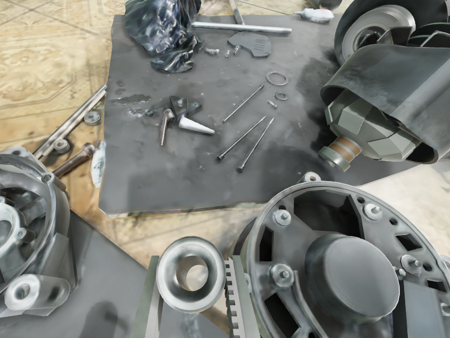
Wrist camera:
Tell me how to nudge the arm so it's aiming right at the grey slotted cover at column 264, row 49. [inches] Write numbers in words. five inches to the right and three inches up
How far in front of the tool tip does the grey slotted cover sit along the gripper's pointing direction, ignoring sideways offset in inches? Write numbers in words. fifteen inches
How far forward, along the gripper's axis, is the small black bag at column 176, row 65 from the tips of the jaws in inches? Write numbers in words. thirteen inches
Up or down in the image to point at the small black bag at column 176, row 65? up
